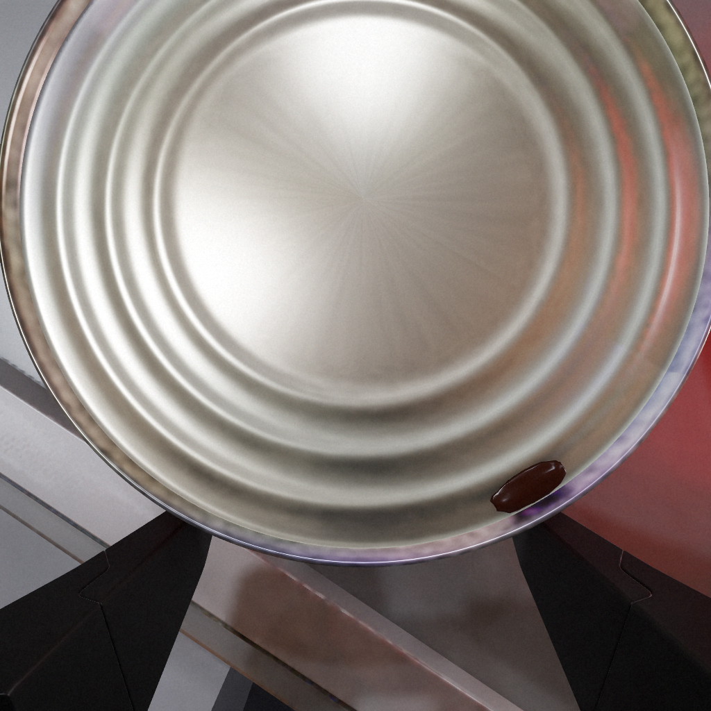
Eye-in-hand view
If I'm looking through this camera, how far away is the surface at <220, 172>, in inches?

~4.5 inches

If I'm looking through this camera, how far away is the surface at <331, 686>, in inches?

~7.7 inches

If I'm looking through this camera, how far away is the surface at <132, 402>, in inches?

~4.4 inches

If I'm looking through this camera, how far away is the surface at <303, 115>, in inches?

~4.5 inches

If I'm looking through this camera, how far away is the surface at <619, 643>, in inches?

~3.7 inches

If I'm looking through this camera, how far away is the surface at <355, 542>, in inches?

~4.4 inches

